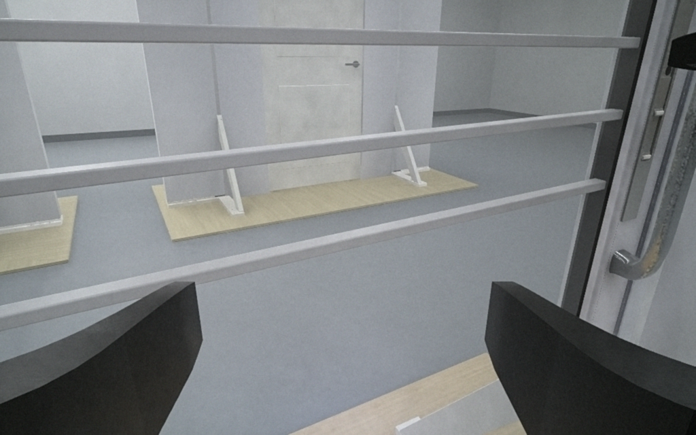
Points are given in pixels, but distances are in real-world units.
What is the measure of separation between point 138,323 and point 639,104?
470 mm

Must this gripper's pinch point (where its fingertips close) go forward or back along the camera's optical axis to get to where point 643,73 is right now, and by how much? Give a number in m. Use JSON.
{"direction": "forward", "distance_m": 0.261}

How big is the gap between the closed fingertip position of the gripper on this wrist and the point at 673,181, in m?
0.377

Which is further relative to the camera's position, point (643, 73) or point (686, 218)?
point (686, 218)

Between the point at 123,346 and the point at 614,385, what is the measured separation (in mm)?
92

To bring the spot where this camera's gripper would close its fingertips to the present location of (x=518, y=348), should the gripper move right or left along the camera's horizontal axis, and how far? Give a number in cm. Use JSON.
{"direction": "right", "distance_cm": 4.4}

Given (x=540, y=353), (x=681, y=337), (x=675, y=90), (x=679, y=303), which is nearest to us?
(x=540, y=353)

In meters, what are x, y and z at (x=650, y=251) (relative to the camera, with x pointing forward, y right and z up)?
(0.395, 0.287, -0.032)

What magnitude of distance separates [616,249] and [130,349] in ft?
1.682

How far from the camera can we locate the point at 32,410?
61mm

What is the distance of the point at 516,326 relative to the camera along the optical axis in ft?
0.344

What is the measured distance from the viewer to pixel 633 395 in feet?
0.210

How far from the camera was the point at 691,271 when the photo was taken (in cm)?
57.3

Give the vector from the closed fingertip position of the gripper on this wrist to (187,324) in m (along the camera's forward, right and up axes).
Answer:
(-0.009, -0.043, -0.002)

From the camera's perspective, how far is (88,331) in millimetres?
87

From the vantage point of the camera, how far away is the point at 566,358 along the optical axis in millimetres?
83

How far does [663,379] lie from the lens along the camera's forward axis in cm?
6.5

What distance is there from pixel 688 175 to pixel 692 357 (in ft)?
1.661

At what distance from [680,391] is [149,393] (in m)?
0.102

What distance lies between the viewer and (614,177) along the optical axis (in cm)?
42.0

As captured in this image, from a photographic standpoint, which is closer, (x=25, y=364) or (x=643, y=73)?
(x=25, y=364)

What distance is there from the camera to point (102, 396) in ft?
0.257

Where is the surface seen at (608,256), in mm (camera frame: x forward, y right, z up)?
(463, 289, -43)

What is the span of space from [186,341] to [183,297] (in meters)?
0.013

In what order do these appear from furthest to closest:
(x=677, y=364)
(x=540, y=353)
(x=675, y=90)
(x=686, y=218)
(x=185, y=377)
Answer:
(x=686, y=218), (x=675, y=90), (x=185, y=377), (x=540, y=353), (x=677, y=364)

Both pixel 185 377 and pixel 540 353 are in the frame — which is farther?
pixel 185 377

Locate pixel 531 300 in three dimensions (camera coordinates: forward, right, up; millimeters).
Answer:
(103, 45, -21)
